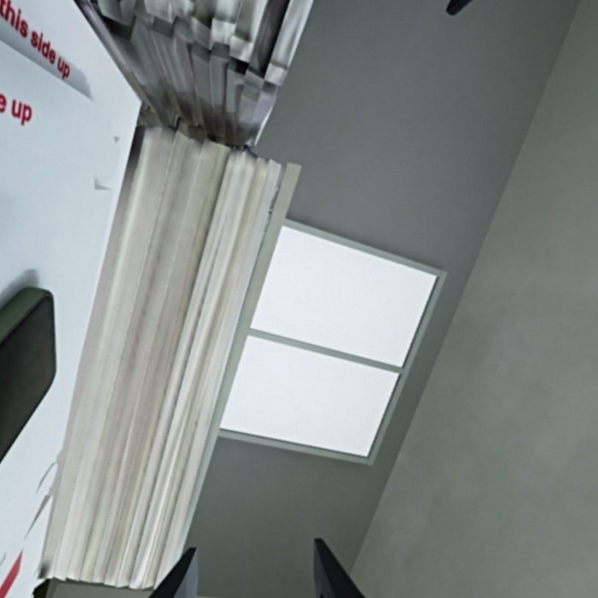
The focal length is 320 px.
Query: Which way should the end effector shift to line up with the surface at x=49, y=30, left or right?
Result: left
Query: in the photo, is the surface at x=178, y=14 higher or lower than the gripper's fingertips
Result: higher
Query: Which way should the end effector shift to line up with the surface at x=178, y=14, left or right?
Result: left
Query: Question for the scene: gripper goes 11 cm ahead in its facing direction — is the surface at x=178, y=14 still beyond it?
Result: yes
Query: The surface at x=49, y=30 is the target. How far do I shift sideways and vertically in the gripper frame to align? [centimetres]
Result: left 9.8 cm, then up 21.5 cm
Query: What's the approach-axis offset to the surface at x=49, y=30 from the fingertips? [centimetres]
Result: about 5.3 cm
